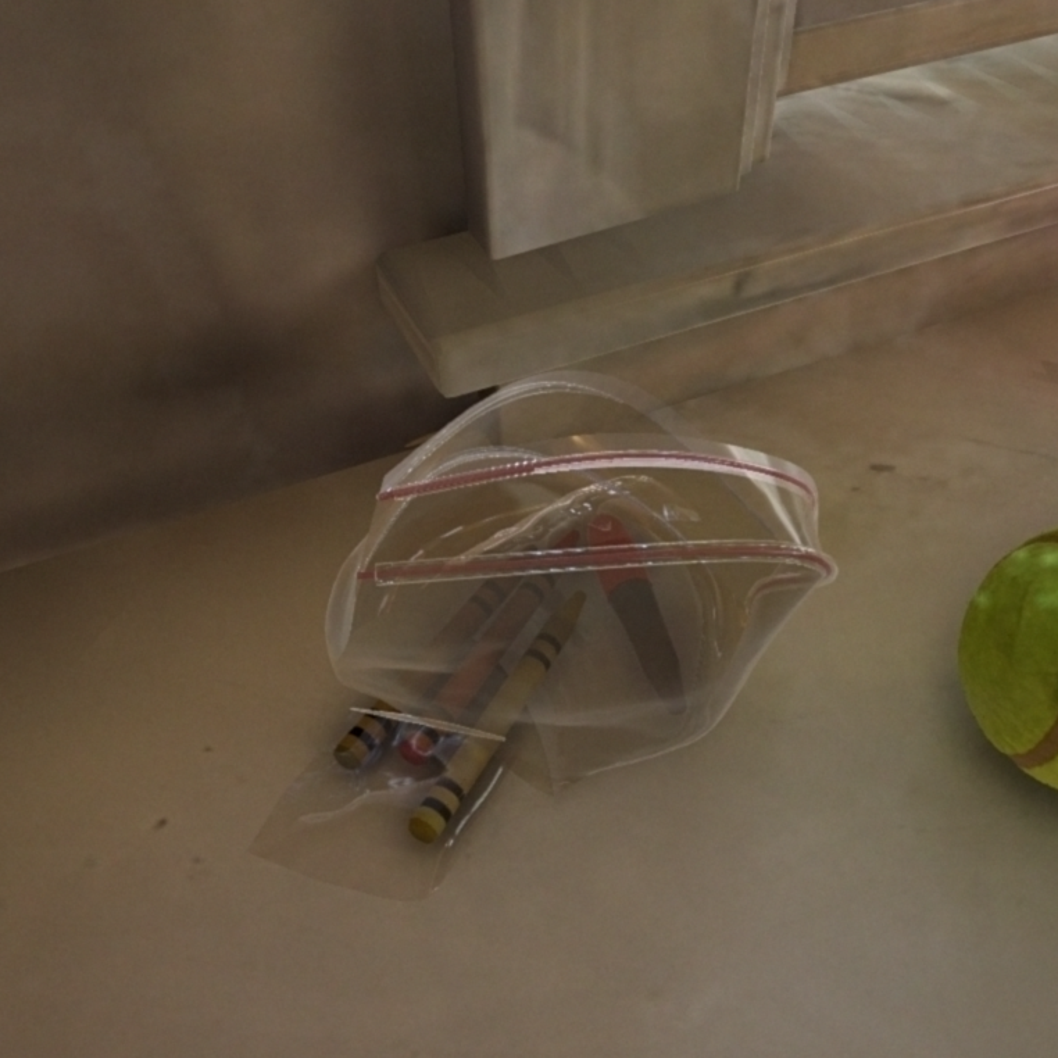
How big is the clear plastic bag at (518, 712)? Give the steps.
True size ~ 12.5 cm
Endpoints: (426, 898), (670, 407)
Size in the image = sqrt((670 - 426)**2 + (898 - 407)**2) = 548 px
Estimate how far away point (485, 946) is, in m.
0.246
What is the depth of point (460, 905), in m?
0.253
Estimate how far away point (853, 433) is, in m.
0.367
